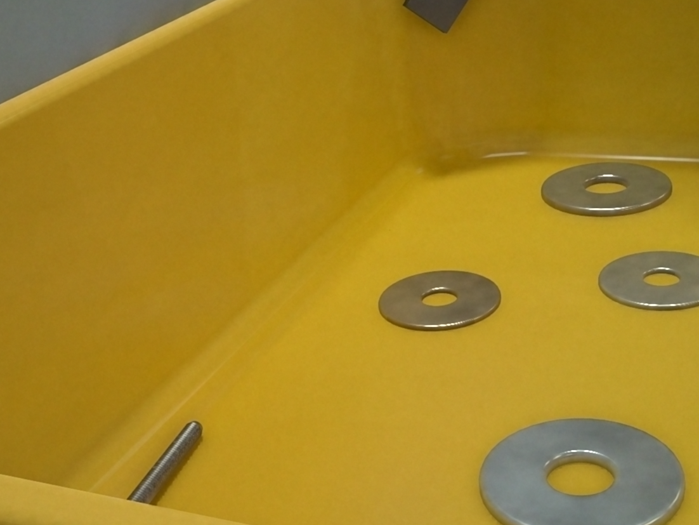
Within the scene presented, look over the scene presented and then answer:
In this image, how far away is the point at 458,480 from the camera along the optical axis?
176 millimetres

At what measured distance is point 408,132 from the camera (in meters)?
0.291

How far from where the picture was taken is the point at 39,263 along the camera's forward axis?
17.6cm

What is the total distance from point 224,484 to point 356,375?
3.7cm

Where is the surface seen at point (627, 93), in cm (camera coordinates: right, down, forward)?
(6.9, -4.2, 28.6)

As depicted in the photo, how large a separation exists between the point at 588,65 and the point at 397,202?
60 millimetres

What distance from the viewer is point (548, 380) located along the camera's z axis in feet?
0.655

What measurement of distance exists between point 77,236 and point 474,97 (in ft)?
0.467

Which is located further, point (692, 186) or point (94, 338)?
point (692, 186)

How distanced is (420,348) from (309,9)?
8.4cm

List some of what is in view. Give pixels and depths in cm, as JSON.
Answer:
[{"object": "silver bolt", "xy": [144, 486], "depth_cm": 17.8}]

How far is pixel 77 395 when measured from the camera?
0.182 metres

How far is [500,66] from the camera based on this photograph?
0.296 m

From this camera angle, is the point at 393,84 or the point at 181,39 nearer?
the point at 181,39

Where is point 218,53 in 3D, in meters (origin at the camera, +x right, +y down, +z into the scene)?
(-0.025, -0.040, 0.221)

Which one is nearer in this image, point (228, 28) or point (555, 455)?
point (555, 455)

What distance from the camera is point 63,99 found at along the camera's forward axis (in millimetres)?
182

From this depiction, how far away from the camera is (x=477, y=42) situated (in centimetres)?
29.4
